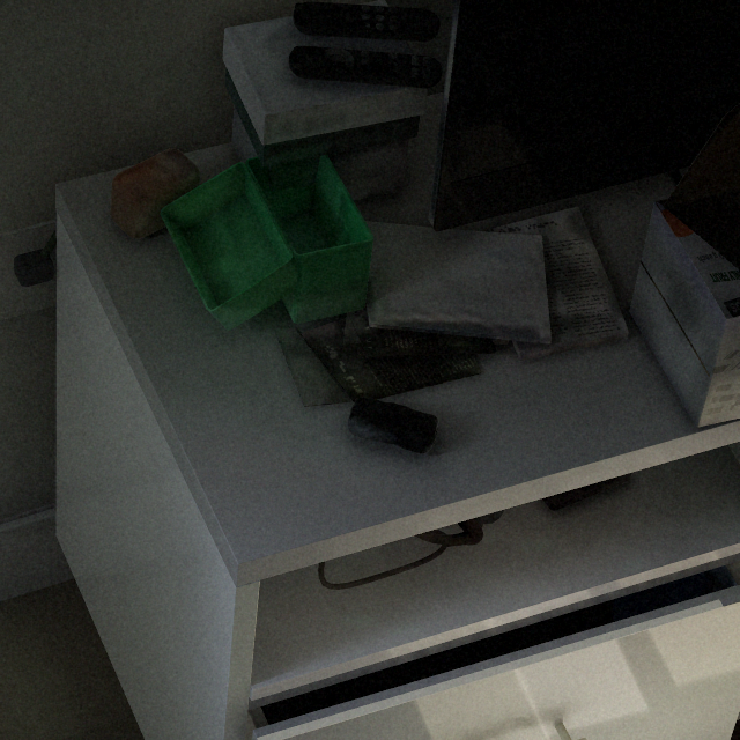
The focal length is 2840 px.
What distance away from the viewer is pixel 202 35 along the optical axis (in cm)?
249.7

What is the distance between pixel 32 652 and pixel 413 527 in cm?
72.8

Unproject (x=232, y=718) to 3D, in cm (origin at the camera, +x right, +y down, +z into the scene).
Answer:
(-11.8, 30.0, 244.4)

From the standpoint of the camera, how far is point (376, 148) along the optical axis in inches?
98.53

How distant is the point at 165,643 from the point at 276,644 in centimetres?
16.5

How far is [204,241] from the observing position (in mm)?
2473

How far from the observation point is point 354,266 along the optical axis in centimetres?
240.3

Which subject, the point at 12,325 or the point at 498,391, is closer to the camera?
the point at 498,391

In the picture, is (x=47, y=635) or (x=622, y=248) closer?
(x=622, y=248)

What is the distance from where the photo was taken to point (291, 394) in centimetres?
239.2

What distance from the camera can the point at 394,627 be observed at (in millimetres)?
2469

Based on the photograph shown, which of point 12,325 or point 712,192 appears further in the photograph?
point 12,325

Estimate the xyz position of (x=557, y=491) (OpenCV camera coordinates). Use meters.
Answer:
(0.158, 0.102, 2.385)

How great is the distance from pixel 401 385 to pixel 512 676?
303 mm

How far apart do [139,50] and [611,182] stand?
433 mm

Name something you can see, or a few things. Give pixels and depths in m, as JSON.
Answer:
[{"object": "green plastic bin", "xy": [302, 228], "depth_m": 2.513}, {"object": "dark printed rectangle", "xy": [380, 343], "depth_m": 2.423}]

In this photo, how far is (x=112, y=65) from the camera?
2.48 m

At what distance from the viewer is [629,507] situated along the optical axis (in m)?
2.58
